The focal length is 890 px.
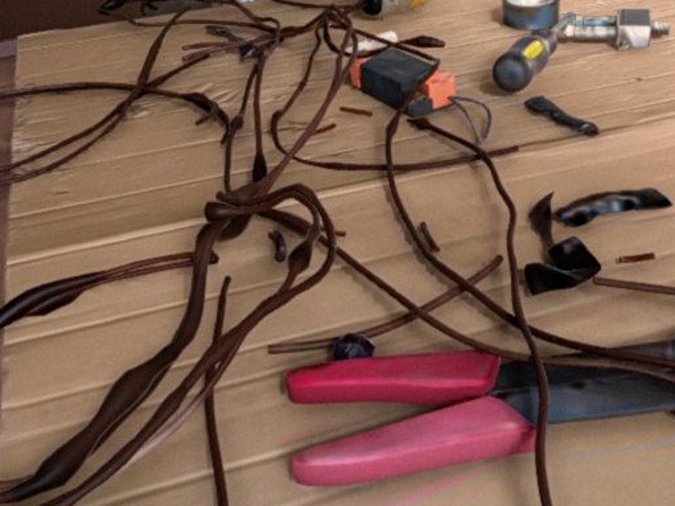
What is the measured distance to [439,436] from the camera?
0.920ft

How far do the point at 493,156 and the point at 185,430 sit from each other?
230 mm

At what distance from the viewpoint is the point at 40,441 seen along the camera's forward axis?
0.313m

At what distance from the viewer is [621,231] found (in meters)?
0.399

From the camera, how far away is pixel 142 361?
34.7 cm

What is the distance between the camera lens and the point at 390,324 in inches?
13.62

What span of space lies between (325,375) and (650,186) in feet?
0.694

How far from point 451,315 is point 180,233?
147 mm

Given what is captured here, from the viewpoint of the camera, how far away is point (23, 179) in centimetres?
49.4

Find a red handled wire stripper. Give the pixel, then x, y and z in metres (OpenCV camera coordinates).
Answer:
(499,412), at (0.053, 0.052, 0.287)

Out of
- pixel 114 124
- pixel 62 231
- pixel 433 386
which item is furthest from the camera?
pixel 114 124

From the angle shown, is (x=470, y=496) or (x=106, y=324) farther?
(x=106, y=324)

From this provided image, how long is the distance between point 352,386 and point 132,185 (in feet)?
0.725

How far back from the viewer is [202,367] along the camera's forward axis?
26.6cm

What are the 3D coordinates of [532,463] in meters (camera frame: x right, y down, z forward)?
(0.063, 0.068, 0.284)

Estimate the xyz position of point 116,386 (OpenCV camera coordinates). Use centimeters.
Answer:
(-7.6, 4.6, 31.0)

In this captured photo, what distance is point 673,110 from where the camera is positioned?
0.507 metres

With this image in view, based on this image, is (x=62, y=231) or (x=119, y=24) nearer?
(x=62, y=231)
